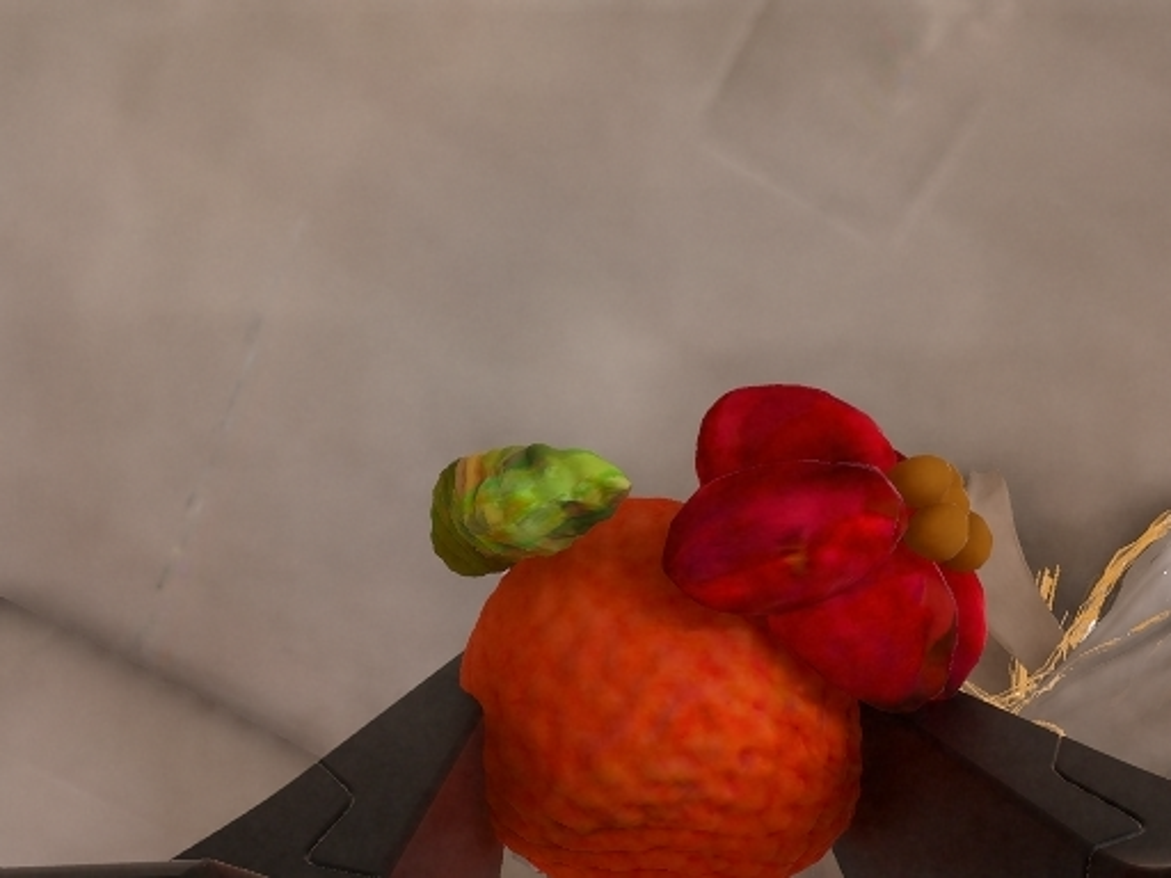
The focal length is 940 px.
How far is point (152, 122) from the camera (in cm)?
14.3
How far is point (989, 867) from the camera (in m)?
0.068
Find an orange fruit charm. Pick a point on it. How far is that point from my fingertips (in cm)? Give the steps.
Where the fingertips would meet: pixel (635, 685), depth ≈ 10.9 cm
Orange fruit charm: pixel (602, 700), depth ≈ 7.7 cm
Forward = object depth − fingertip depth = 7.7 − 10.9 = -3.2 cm
Right of the fingertips ≈ -0.4 cm
Down from the fingertips ≈ -0.7 cm
Distance = √(forward² + right² + down²) = √((-3.2)² + (-0.4)² + (-0.7)²) = 3.3 cm
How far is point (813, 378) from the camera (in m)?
0.148
